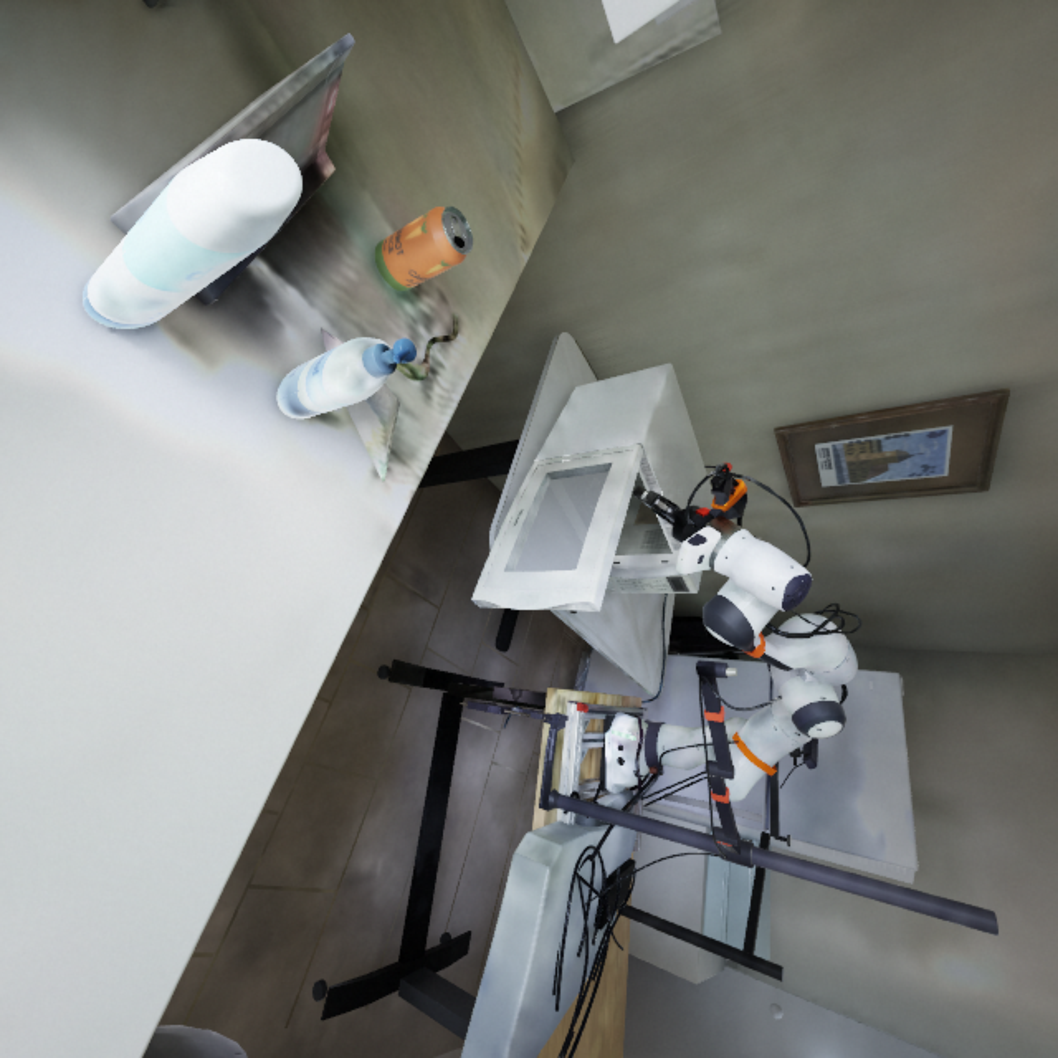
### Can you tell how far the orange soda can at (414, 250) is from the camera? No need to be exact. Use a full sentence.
Relative to the camera, the orange soda can at (414, 250) sits at a depth of 62 centimetres.

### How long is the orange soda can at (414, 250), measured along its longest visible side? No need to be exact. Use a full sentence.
The physical length of the orange soda can at (414, 250) comes to roughly 13 centimetres.

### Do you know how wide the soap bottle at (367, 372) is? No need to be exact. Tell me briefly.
The soap bottle at (367, 372) is approximately 6 centimetres in width.

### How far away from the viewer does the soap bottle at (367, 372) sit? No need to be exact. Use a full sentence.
The soap bottle at (367, 372) is at a depth of 49 centimetres.

